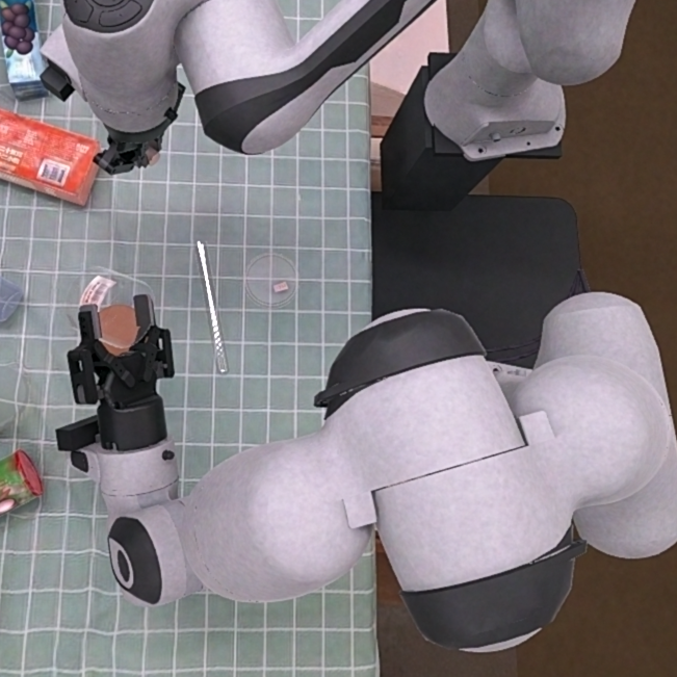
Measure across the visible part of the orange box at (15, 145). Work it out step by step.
True span ≈ 9.6 cm
Edge pixels: (5, 179), (25, 117)
Span in pixels = sqrt((25 - 5)^2 + (179 - 117)^2) = 65 px
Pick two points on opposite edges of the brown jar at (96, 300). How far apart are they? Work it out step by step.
True span ≈ 9.9 cm
Edge pixels: (67, 289), (150, 322)
Span in pixels = sqrt((150 - 67)^2 + (322 - 289)^2) = 89 px
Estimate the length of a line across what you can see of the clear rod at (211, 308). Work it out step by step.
True span ≈ 19.7 cm
Edge pixels: (199, 241), (224, 376)
Span in pixels = sqrt((224 - 199)^2 + (376 - 241)^2) = 137 px
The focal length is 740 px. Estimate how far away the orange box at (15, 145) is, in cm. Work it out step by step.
Depth = focal length * true span / span in pixels = 740 * 9.6 / 65 = 109.3 cm
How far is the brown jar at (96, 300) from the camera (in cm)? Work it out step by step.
Depth = focal length * true span / span in pixels = 740 * 9.9 / 89 = 82.3 cm
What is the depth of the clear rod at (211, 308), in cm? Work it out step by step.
Depth = focal length * true span / span in pixels = 740 * 19.7 / 137 = 106.4 cm
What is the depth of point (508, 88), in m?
1.00
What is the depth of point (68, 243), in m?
1.07
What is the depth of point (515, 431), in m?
0.47
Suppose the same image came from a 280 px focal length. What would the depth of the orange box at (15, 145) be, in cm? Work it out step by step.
Depth = focal length * true span / span in pixels = 280 * 9.6 / 65 = 41.4 cm
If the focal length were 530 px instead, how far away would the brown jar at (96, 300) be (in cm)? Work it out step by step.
Depth = focal length * true span / span in pixels = 530 * 9.9 / 89 = 59.0 cm
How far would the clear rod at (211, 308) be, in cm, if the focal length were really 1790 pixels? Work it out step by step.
Depth = focal length * true span / span in pixels = 1790 * 19.7 / 137 = 257.4 cm
